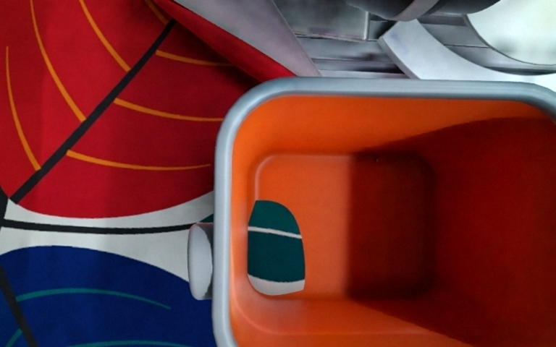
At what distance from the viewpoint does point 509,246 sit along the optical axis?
0.246m

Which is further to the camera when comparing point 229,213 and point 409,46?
point 409,46

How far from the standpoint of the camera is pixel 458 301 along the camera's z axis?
0.287 metres

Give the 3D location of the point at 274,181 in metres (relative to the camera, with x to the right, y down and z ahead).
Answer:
(-0.002, 0.005, 0.332)

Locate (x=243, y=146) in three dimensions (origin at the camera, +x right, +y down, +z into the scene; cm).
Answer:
(-1.9, -1.5, 25.0)

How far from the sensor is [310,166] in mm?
335

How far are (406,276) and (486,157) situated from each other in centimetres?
11.0

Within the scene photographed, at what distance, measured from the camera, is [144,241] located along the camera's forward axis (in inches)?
12.85

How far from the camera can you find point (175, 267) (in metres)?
0.326

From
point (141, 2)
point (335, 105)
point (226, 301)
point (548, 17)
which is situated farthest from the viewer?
point (141, 2)

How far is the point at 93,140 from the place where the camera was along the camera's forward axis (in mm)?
330

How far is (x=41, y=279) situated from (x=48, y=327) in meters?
0.033

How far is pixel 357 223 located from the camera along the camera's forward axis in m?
0.333

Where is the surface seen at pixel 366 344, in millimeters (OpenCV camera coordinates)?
(45, 86, 233)

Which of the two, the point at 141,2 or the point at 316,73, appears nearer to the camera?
the point at 316,73

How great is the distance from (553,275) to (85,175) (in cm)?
29.0

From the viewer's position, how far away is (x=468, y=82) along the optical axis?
0.628 ft

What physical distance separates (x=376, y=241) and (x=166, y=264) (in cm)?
15.0

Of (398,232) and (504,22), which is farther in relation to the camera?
(398,232)

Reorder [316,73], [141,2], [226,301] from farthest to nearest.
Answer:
1. [141,2]
2. [316,73]
3. [226,301]

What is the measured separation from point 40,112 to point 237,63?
145 mm

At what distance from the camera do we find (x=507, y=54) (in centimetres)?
27.7

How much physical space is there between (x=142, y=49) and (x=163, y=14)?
0.031 m
